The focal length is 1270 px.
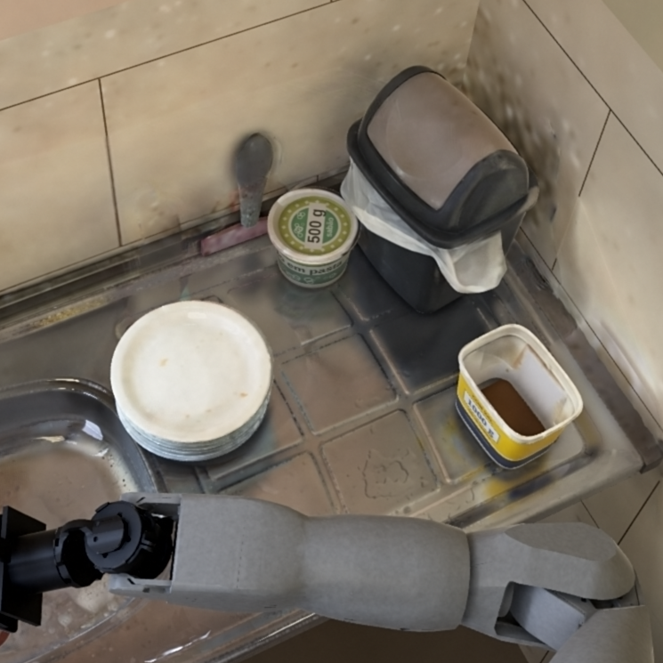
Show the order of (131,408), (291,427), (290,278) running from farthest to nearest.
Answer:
1. (290,278)
2. (291,427)
3. (131,408)

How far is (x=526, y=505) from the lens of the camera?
1622 millimetres

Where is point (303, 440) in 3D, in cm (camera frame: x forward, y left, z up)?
(165.9, 3.6, -14.1)

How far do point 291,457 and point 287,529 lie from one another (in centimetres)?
44.9

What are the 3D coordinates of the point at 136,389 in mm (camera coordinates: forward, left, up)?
(1564, 239, -71)

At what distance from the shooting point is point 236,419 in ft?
5.058

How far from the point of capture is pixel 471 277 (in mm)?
1608

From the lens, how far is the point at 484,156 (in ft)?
5.010

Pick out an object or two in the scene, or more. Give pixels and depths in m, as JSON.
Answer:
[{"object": "grey utensil", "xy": [250, 183], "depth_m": 1.718}, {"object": "yellow open tub", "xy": [528, 364], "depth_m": 1.661}, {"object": "stacked white plates", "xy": [173, 378], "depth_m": 1.576}, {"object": "bin lid", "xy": [433, 154], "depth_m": 1.555}, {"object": "white bin bag", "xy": [371, 209], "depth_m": 1.643}]

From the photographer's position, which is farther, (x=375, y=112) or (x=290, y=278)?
(x=290, y=278)

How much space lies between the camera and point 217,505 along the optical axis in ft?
3.927

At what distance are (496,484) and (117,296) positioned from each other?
56.9 cm

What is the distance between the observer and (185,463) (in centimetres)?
163.4

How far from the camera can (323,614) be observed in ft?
3.994

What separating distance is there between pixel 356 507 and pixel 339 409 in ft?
0.450

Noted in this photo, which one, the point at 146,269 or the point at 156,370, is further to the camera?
the point at 146,269

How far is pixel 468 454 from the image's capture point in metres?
1.662

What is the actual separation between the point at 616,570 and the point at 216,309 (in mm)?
623
